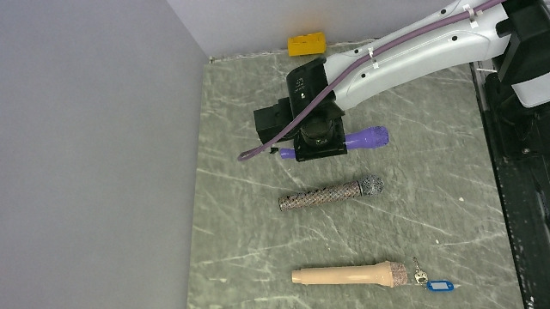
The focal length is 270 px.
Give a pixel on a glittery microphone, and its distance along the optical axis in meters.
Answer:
(313, 196), 0.614 meters

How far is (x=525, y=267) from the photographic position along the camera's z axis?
534mm

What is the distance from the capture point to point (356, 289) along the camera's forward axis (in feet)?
1.914

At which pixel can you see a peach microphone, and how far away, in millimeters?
(376,275), 546 millimeters

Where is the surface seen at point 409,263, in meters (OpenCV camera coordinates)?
(0.287, 0.232, 0.576)

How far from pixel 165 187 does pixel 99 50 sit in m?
0.296

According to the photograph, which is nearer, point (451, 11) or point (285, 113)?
point (451, 11)

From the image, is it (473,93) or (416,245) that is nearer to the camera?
(416,245)

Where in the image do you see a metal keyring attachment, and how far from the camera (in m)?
[419,275], 0.564 m

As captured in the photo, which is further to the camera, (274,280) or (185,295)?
(185,295)

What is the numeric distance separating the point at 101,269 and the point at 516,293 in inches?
29.84

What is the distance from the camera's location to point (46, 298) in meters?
0.344

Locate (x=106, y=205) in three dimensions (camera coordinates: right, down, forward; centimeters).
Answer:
(-27.5, 8.3, 44.1)

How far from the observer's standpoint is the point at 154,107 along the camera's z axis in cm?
57.7

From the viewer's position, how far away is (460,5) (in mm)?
275

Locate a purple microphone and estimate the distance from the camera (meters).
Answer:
[372, 136], 0.560 meters

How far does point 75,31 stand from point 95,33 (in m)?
0.040

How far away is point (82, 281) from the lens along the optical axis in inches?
15.47

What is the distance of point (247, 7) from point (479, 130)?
24.48 inches

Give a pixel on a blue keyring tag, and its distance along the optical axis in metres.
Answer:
(445, 286), 0.545 metres

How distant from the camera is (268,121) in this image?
1.373 feet

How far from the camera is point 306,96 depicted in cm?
34.9
